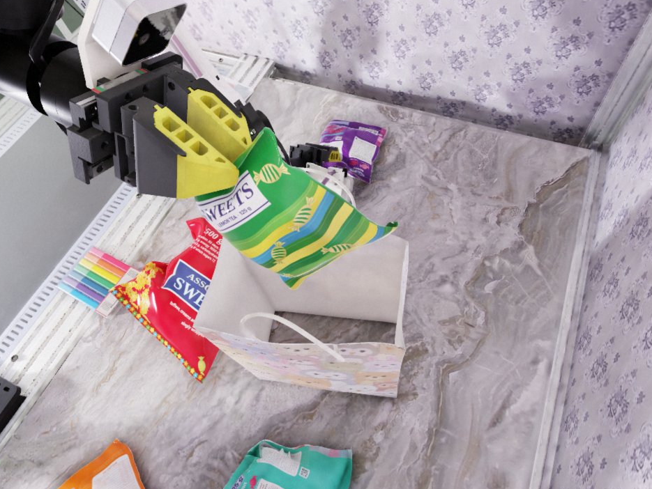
Q1. What's the as-the-crow-flies distance from pixel (326, 327) to the paper bag near (229, 311) (inches)? Round it. Digits only.
A1. 9

Q2. How far off is pixel (155, 42) from the green snack bag near (291, 204) (inches)? Round it. Digits only.
A2. 5

Q3. Distance of pixel (326, 327) from the lens (inches)? Round it. Digits only.
A3. 28

Q4. Is the paper bag near (229, 311) or the green snack bag near (291, 204) the nearer one?
A4. green snack bag

Q5. I want the one farther from the camera, pixel (425, 267) or pixel (155, 42).
A5. pixel (425, 267)

